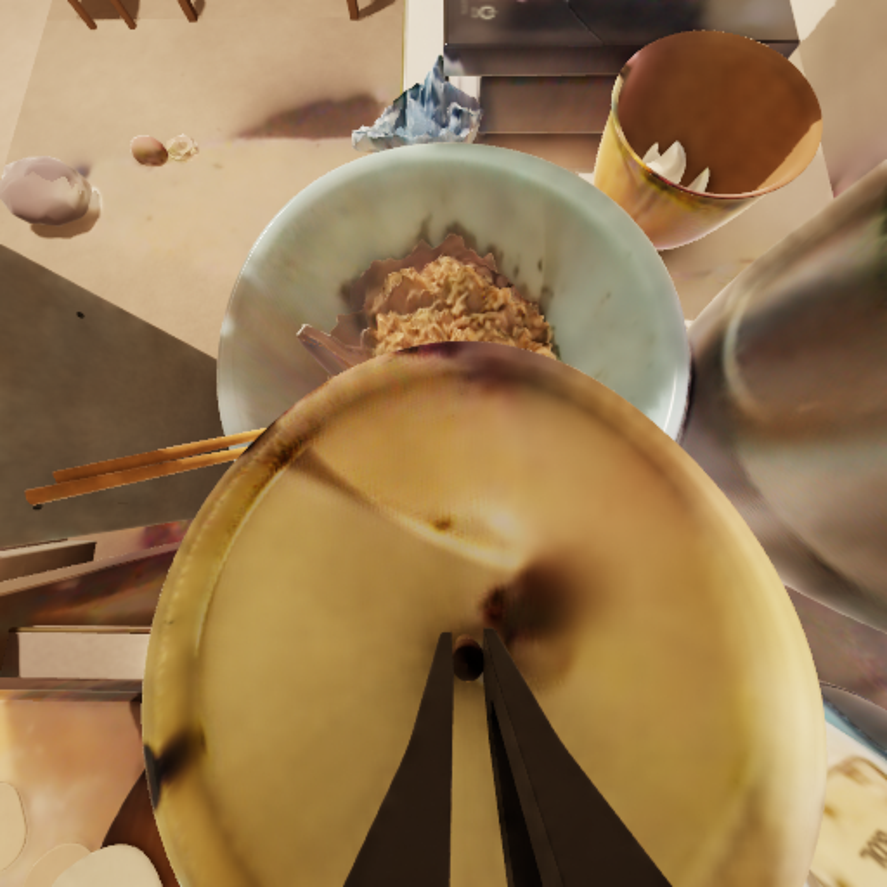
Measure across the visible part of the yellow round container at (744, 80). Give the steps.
Real size ≈ 19.9 cm
Edges: (645, 47), (748, 207)
Apparent size = √((748 - 645)² + (207 - 47)²) = 190 px
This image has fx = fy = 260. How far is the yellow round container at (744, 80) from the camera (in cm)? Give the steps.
Depth = focal length · real size / apparent size = 260 · 19.9 / 190 = 27.2 cm
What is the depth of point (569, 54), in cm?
29.4
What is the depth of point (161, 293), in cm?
124.7
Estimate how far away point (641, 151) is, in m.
0.352
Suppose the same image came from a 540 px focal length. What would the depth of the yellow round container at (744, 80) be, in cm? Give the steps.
Depth = focal length · real size / apparent size = 540 · 19.9 / 190 = 56.6 cm
